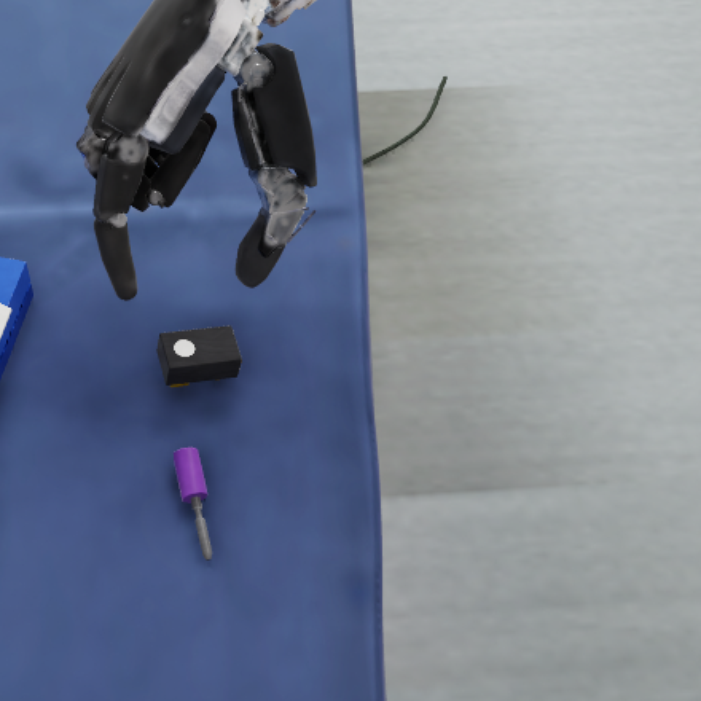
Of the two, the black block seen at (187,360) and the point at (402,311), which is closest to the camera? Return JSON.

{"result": "black block seen at (187,360)"}

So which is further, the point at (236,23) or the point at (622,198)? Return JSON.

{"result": "point at (622,198)"}

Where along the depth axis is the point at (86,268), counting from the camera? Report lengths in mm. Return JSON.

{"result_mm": 609}

